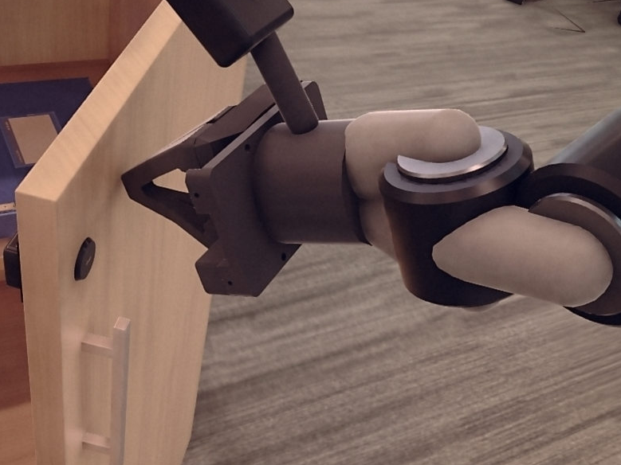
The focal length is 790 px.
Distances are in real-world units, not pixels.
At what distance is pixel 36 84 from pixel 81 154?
2.287 ft

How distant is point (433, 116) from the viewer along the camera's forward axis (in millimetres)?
284

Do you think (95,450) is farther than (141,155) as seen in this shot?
Yes

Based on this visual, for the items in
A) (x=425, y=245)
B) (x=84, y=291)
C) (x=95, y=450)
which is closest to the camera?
(x=425, y=245)

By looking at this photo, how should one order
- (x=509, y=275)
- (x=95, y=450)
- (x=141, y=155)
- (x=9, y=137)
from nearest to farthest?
(x=509, y=275), (x=141, y=155), (x=95, y=450), (x=9, y=137)

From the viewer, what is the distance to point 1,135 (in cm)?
91.1

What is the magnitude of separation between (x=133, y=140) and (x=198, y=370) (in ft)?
2.227

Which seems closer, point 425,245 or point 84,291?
point 425,245

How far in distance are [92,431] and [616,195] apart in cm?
38.9

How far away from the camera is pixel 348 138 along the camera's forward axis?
1.083 feet

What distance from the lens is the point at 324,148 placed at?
13.20 inches

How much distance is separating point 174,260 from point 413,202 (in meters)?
0.411

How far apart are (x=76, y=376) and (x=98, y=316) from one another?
0.035 metres

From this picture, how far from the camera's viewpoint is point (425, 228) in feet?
0.915

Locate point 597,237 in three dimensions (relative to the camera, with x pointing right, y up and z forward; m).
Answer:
(0.091, -0.002, 0.248)

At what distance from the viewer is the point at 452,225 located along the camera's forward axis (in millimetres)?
274

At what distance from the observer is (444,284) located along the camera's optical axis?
0.289 meters

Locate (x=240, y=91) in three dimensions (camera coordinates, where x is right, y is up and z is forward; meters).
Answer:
(-0.069, 0.139, 0.781)

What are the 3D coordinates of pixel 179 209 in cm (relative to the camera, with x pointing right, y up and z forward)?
(-6.7, 1.2, 40.8)

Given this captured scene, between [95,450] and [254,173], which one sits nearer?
[254,173]

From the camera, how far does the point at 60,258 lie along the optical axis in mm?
358

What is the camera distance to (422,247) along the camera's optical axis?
28.4cm

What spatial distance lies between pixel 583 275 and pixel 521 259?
0.067 ft
